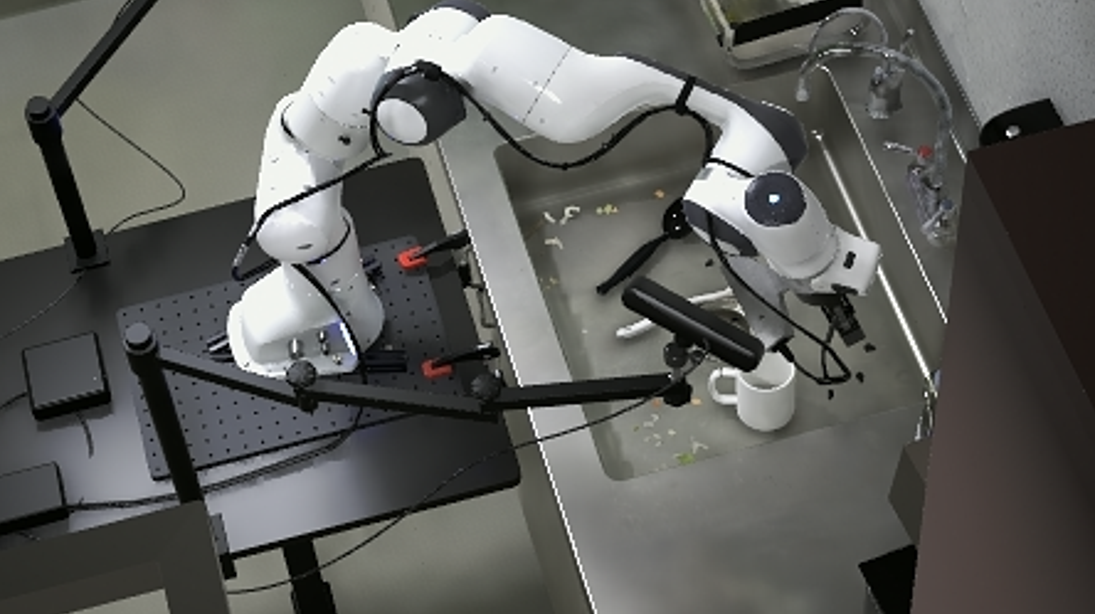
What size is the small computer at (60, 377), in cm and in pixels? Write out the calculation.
True size ≈ 11.5 cm
Edge pixels: (27, 386), (105, 366)
Size in the image = √((105 − 27)² + (386 − 366)²) = 81 px
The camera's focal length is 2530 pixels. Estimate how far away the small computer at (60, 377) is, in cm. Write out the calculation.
Distance = focal length × true size / size in the image = 2530 × 11.5 / 81 = 359.2 cm
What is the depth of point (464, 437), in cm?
354.2
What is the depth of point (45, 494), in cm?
351.6
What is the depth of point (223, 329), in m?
3.681
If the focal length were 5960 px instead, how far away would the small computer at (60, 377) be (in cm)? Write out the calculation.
Distance = focal length × true size / size in the image = 5960 × 11.5 / 81 = 846.2 cm
